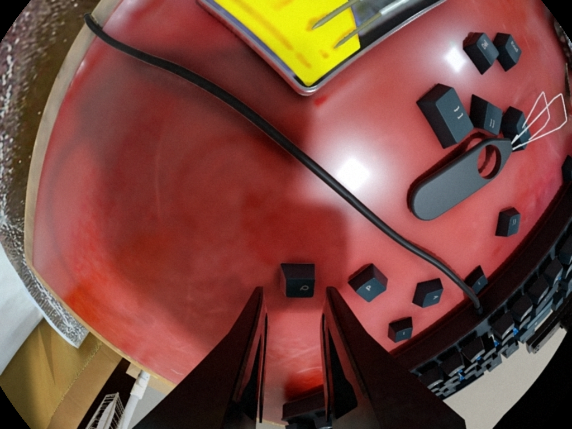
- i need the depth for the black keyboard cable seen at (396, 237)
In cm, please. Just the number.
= 10.6
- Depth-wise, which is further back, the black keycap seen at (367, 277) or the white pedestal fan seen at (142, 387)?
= white pedestal fan
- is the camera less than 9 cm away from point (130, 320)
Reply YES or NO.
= NO
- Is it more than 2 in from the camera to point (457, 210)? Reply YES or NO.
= YES
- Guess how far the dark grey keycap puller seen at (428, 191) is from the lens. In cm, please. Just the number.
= 9.4
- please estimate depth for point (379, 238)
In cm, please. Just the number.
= 11.2
